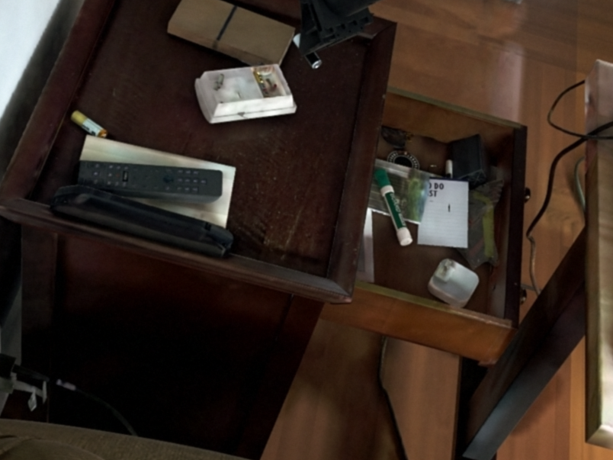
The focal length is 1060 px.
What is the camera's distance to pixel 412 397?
199.5cm

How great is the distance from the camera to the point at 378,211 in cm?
150.0

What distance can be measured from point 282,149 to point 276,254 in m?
0.171

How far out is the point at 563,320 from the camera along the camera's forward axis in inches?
57.54

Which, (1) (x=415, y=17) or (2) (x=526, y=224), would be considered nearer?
(2) (x=526, y=224)

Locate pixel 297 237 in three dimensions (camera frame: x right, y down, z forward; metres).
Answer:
(-0.011, 0.009, 1.312)

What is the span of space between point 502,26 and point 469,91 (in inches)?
10.91

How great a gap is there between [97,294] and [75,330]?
10.4 cm

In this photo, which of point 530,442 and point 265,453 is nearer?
point 265,453

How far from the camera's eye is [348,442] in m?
1.912

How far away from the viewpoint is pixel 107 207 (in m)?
1.226

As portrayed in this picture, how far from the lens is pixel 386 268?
1448 millimetres

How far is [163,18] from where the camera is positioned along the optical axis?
4.900 feet

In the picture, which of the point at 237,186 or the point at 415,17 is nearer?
the point at 237,186

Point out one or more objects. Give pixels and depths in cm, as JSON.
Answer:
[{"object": "brown notebook", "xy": [262, 48], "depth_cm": 146.8}, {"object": "black remote", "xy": [194, 185], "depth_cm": 128.6}, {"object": "long black case", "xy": [79, 200], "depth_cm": 122.2}, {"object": "white charger", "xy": [460, 285], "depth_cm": 143.5}, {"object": "black container", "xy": [466, 166], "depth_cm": 156.4}, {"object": "white box", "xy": [239, 101], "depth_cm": 137.4}]

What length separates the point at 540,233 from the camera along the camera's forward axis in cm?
231.0

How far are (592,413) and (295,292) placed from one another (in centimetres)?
37.1

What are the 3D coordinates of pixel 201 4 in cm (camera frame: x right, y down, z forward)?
(-14.7, -31.5, 149.3)
